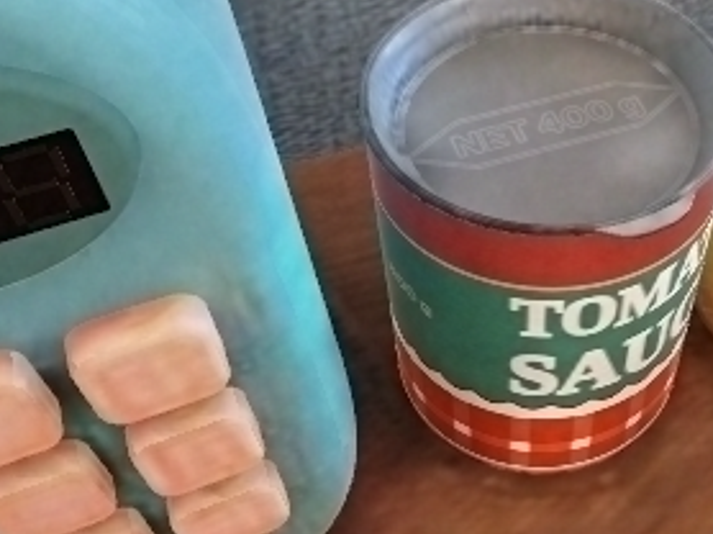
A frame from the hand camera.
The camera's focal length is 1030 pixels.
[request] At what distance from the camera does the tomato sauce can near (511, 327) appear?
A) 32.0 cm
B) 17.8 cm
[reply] B
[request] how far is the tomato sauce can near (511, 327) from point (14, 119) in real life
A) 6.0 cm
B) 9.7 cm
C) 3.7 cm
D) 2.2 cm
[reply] B
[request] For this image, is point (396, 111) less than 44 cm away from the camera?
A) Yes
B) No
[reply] A
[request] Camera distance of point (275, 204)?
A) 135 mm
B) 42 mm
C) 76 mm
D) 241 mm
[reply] A
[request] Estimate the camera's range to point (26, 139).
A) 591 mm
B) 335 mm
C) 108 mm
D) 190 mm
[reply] C
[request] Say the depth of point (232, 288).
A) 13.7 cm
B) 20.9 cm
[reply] A
